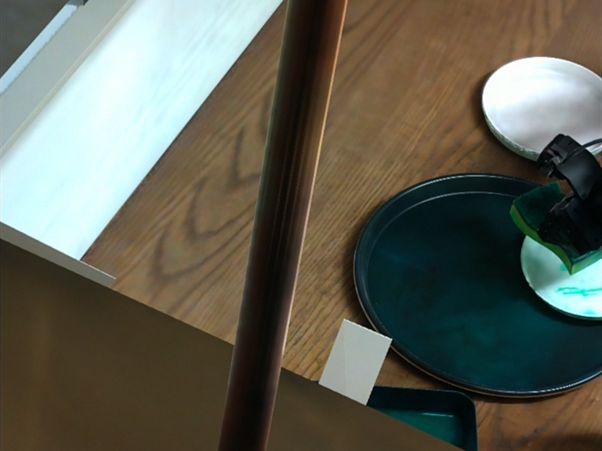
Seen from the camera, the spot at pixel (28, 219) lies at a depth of 2.66 meters.
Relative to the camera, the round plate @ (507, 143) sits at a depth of 3.09 meters.
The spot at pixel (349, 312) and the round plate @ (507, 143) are 0.37 meters apart.
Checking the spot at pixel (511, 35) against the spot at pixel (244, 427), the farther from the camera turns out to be the spot at pixel (511, 35).
